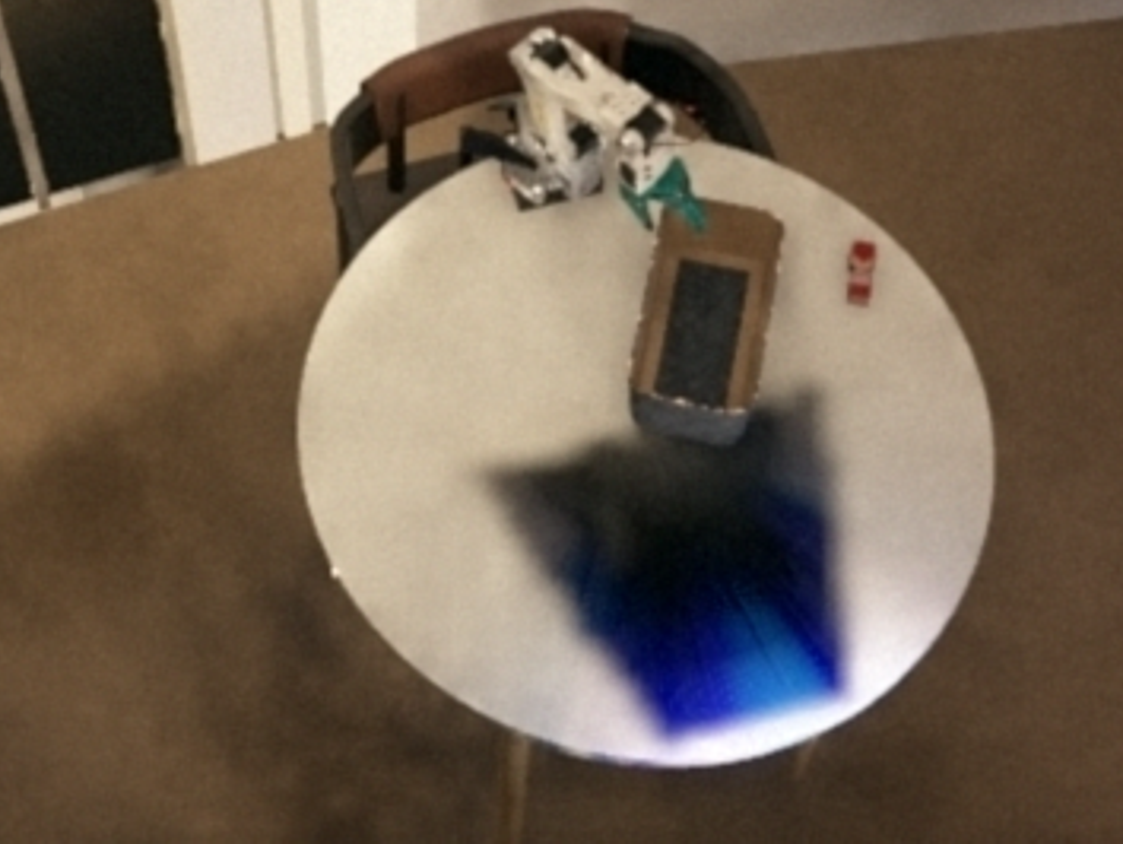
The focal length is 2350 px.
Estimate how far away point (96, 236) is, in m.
3.548
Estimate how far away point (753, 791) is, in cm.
301.1
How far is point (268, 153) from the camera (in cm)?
361.2
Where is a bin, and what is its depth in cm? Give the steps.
Pixel: (699, 293)
Opposite edges: (681, 437), (728, 203)
Apparent span = sqrt((728 - 681)^2 + (437 - 203)^2) = 239 px
True span ≈ 26.4 cm
Depth = focal length * true span / apparent span = 2350 * 26.4 / 239 = 259.6 cm
